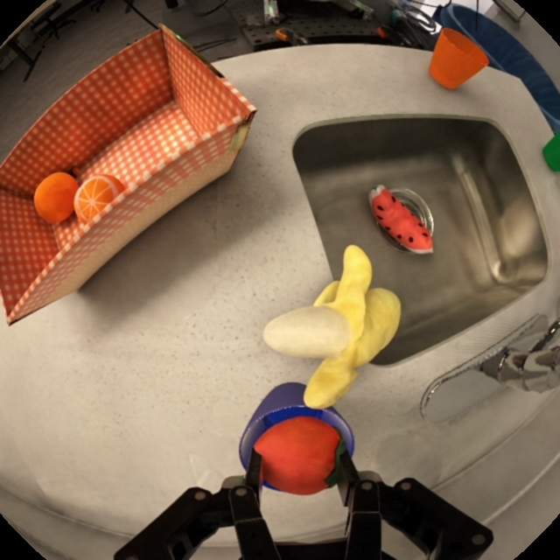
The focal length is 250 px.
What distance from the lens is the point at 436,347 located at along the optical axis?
0.724ft

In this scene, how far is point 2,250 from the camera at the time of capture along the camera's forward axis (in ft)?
0.44

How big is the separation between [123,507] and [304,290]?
402 millimetres

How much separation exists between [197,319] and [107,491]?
313mm

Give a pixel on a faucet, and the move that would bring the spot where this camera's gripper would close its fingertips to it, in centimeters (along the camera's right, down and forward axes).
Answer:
[444, 403], offset (16.3, 2.2, 7.5)

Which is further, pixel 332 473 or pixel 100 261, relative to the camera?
pixel 100 261

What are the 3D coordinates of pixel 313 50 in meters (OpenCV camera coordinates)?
(0.046, -0.311, 0.238)

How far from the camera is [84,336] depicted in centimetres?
21.6

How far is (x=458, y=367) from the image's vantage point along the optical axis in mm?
216

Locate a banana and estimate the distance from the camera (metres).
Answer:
(349, 315), 0.164 metres

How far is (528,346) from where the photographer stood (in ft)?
0.66

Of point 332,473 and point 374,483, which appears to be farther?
point 332,473

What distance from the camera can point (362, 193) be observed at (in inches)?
14.95

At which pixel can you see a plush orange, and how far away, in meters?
[64, 188], 0.184 meters

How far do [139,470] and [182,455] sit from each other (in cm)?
7.6

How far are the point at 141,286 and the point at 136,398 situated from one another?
11.9 centimetres

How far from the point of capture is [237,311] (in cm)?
21.9

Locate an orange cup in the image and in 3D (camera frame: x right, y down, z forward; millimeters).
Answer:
[446, 64], at (225, -291, 194)

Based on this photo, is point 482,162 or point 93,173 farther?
point 482,162

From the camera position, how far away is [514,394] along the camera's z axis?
21.5cm

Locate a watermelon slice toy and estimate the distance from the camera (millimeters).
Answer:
(415,240), 336 millimeters

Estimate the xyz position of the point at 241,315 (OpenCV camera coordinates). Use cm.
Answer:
(-3.4, 3.1, 21.9)

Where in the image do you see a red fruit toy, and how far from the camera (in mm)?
(300, 445), 117 mm
